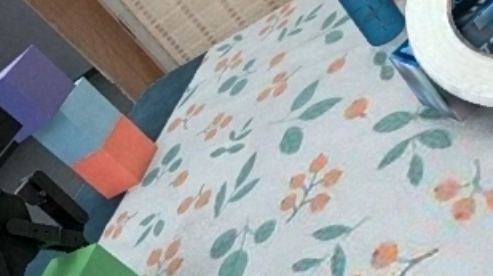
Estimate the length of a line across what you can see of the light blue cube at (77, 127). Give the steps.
True span ≈ 9.6 cm
Endpoints: (55, 154), (103, 96)
Span in the image = √((103 − 55)² + (154 − 96)²) = 75 px
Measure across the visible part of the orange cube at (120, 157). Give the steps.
True span ≈ 9.7 cm
Endpoints: (93, 186), (144, 134)
Span in the image = √((144 − 93)² + (186 − 134)²) = 73 px
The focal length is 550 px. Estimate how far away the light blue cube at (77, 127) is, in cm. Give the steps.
Distance = focal length × true span / span in the image = 550 × 9.6 / 75 = 70.4 cm
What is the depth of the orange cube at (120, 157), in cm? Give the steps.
Distance = focal length × true span / span in the image = 550 × 9.7 / 73 = 73.1 cm
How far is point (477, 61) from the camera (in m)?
0.338
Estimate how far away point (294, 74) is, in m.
0.627
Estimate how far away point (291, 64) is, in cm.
65.2
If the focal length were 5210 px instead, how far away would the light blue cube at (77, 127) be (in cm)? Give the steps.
Distance = focal length × true span / span in the image = 5210 × 9.6 / 75 = 666.9 cm
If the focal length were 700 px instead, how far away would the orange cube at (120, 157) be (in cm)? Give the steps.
Distance = focal length × true span / span in the image = 700 × 9.7 / 73 = 93.0 cm
